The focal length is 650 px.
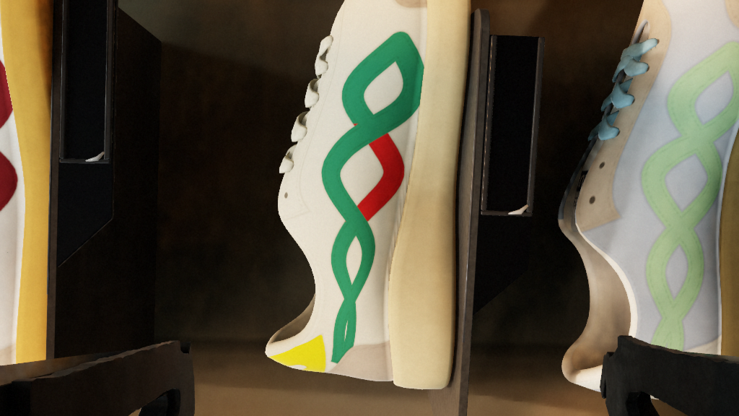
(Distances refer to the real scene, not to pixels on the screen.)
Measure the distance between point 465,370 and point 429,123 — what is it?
0.113m

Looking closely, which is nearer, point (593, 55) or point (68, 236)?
point (68, 236)

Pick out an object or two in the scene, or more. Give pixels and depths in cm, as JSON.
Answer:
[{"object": "white sneaker", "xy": [392, 318], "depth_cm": 29.9}]

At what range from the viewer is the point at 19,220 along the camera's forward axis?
305mm

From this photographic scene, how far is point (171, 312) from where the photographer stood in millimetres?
414

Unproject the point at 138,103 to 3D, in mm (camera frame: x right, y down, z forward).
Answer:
(-134, -61, 381)

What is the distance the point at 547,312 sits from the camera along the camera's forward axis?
0.414 meters

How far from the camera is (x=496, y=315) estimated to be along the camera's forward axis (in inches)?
16.31

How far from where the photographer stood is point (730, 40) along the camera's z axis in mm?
292

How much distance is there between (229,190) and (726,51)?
0.284 metres

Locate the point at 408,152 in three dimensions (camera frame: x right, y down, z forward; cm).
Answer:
(1.8, -2.6, 30.2)

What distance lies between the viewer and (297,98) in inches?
16.45

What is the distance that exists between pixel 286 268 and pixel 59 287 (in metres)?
0.151

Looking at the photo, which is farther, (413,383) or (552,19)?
(552,19)

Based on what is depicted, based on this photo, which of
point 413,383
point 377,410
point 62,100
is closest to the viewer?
point 62,100

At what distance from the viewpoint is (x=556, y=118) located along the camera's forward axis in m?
0.418

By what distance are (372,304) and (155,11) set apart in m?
0.250

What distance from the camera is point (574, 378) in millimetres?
331
